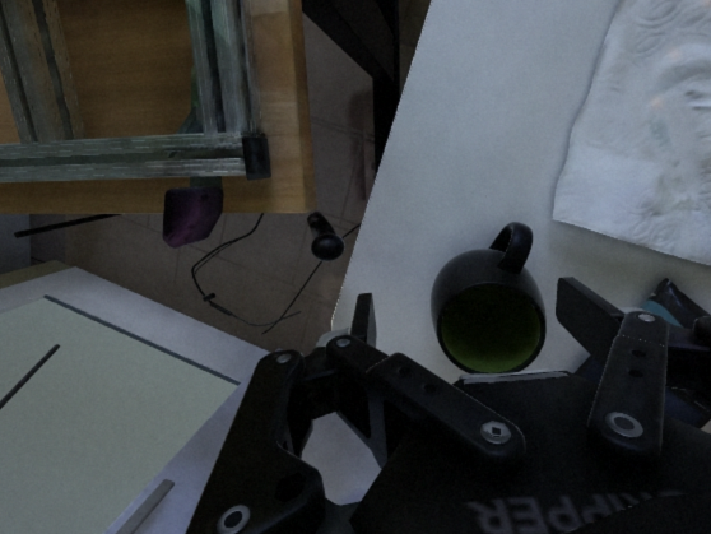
What's the spacing between the jaw tips and the black mug near 487,320?
22.9cm.
Am I, at my fingertips, closer than 10cm to the spot at 482,135? Yes or no?
No.
Please estimate how far the spot at 644,235 lies ahead of the gripper tips along its pointing axis.
15.4cm.
left or right to line up w/ the spot at 644,235?
Right.
